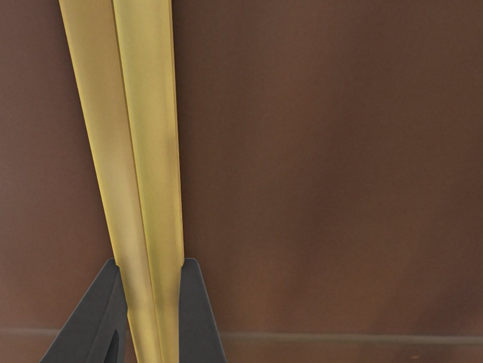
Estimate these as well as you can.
how far ahead along the gripper direction is pixel (34, 63)
Roughly is fine.
Answer: 1 centimetre
left or right for pixel (451, 25)
Answer: right
In which lateral direction, left or right, does pixel (34, 63) sit relative to the gripper?
Answer: left
How far in front of the end effector tip, along its axis, is pixel (451, 25)? Roughly is fine.
Answer: 1 centimetre
fingertips—pixel (186, 54) distance? Roughly is fine.
Answer: 5 centimetres
